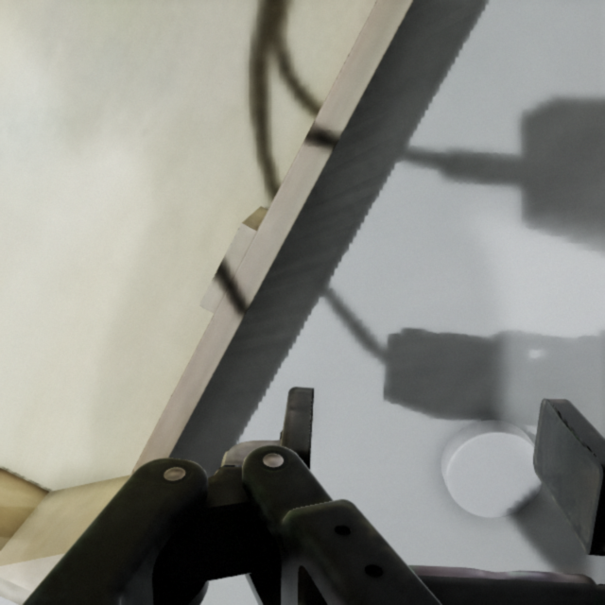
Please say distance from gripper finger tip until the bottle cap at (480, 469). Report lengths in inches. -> Roughly 4 inches.
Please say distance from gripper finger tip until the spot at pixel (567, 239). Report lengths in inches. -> Roughly 4 inches.
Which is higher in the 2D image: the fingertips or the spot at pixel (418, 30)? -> The spot at pixel (418, 30).
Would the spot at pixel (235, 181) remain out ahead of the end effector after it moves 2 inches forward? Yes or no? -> Yes.
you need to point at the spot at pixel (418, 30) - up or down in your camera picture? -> Up.
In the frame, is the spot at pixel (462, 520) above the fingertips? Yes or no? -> No.
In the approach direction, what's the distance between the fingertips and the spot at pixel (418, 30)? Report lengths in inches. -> Roughly 3 inches.
